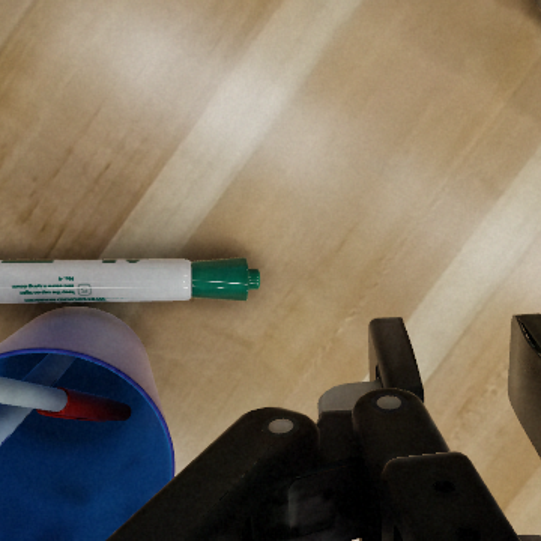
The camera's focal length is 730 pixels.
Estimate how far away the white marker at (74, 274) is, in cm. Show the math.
True size ≈ 1.7 cm
Edges: (74, 260), (74, 301)
Size in the image = 301 - 260 = 41 px
Depth = focal length · true size / size in the image = 730 · 1.7 / 41 = 30.3 cm
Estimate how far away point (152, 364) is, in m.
0.326
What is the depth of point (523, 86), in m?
0.331
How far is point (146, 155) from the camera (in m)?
0.309
